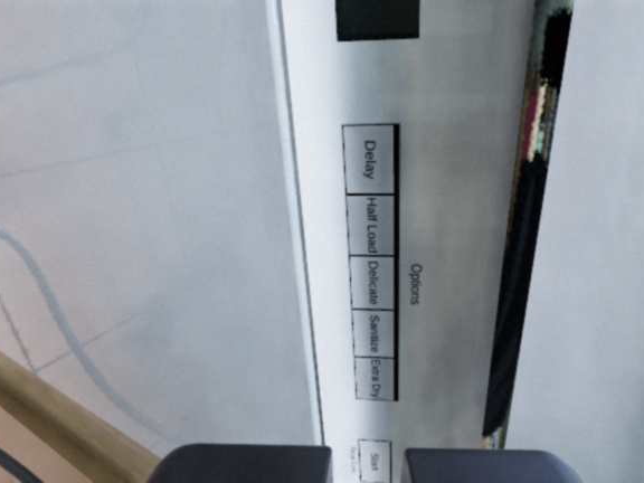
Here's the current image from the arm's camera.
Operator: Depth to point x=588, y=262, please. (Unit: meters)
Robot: 0.076 m
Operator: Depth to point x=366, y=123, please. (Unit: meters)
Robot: 0.109 m
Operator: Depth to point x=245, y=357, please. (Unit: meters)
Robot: 0.168 m
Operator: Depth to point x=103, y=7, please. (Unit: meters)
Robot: 0.137 m
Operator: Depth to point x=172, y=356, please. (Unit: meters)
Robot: 0.204 m
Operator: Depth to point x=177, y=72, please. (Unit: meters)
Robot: 0.129 m
